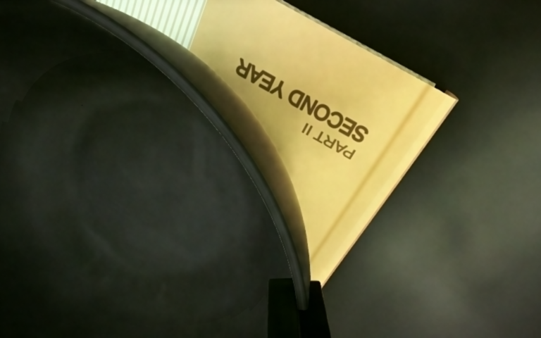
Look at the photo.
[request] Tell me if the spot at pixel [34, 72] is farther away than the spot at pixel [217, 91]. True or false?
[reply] True.
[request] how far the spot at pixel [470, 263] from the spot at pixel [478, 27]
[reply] About 11.7 cm.
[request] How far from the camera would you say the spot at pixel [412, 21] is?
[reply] About 15.7 cm.
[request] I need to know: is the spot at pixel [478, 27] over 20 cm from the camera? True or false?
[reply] False.
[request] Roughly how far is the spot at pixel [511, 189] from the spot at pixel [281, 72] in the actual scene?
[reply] About 12.4 cm.
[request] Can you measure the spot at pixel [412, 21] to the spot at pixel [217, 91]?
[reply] About 11.4 cm.
